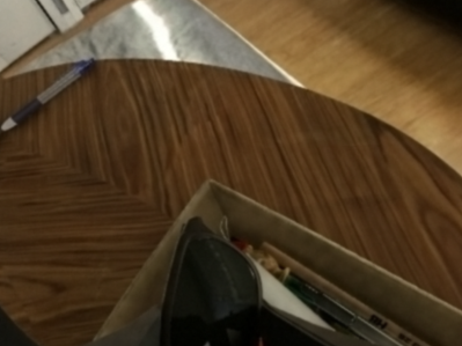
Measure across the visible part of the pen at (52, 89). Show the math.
Real span ≈ 13.9 cm
Opposite edges: (2, 128), (93, 58)
Span in the image = √((93 − 2)² + (128 − 58)²) = 115 px
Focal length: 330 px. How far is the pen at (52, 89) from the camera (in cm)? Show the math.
Distance from the camera = focal length × real span / span in the image = 330 × 13.9 / 115 = 39.9 cm
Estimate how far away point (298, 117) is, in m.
0.314
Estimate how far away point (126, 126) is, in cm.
36.0
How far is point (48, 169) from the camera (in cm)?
36.4
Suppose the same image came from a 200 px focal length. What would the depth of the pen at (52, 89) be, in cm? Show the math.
Distance from the camera = focal length × real span / span in the image = 200 × 13.9 / 115 = 24.2 cm
